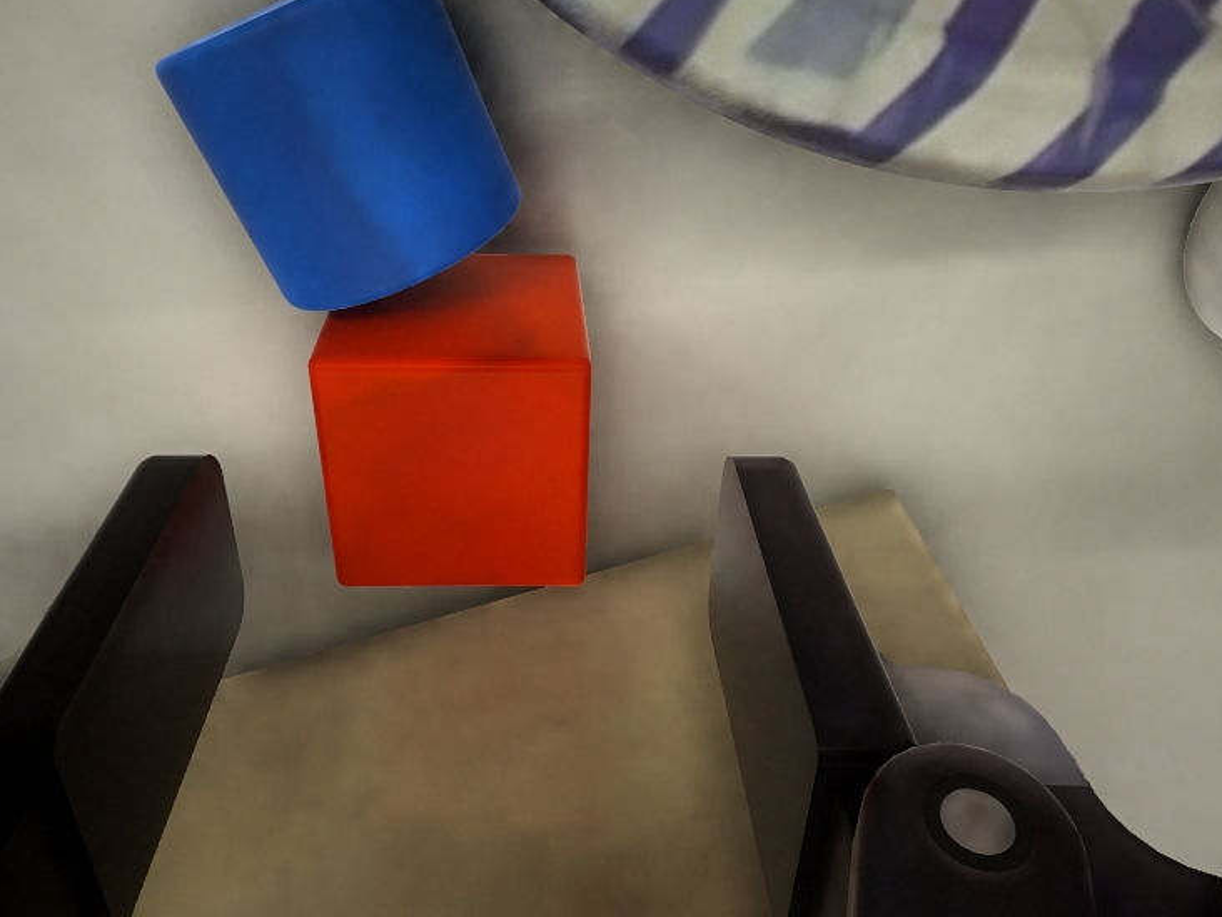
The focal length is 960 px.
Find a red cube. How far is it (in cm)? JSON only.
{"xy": [469, 455], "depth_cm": 10.2}
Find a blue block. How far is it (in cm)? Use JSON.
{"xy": [343, 172], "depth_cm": 8.9}
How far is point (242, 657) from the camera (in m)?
0.156
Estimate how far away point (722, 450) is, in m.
0.138
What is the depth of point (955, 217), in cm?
12.2
